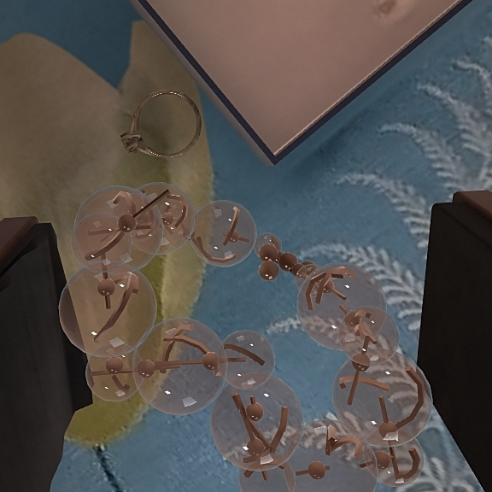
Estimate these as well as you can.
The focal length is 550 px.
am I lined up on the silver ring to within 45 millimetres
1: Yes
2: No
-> 1
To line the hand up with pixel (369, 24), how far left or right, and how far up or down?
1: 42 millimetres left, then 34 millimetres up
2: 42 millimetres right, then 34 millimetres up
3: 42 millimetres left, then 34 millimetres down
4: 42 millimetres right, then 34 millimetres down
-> 2
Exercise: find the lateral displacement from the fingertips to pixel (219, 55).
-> 2 millimetres left
